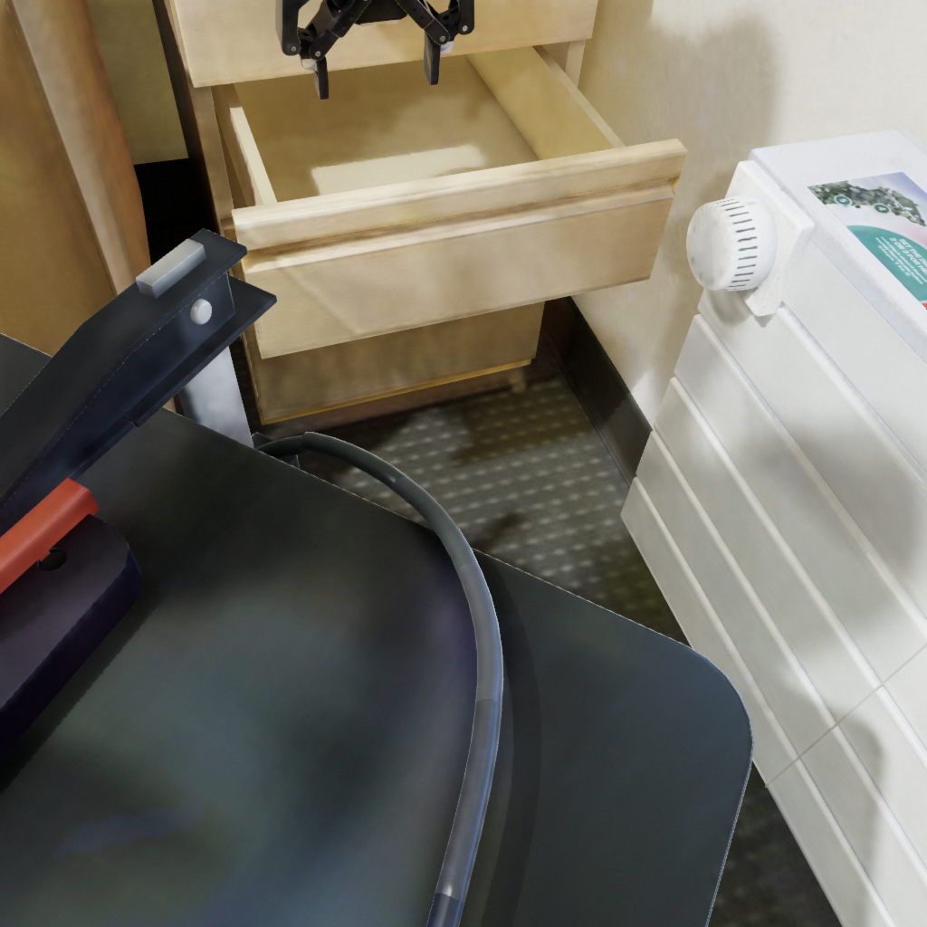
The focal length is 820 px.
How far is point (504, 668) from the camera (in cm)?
18.0
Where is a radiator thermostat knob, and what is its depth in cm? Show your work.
Pixel: (734, 242)
Endpoints: (726, 198), (738, 290)
Size in the image = sqrt((738 - 726)^2 + (290 - 198)^2) = 93 px
True size ≈ 6.1 cm
Depth = focal length * true size / size in the image = 820 * 6.1 / 93 = 53.8 cm
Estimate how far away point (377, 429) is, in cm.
118.7
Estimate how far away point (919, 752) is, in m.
0.539
